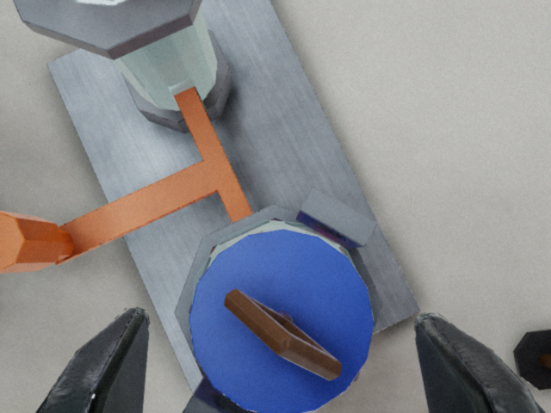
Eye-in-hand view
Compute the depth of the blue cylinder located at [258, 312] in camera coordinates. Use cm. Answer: 8.5 centimeters
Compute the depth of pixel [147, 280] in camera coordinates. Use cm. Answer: 22.8 centimeters
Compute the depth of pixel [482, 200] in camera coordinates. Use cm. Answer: 24.0 centimeters
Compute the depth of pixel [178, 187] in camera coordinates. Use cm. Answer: 19.3 centimeters
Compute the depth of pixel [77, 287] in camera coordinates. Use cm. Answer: 23.6 centimeters
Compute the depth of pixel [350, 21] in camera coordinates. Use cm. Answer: 24.7 centimeters
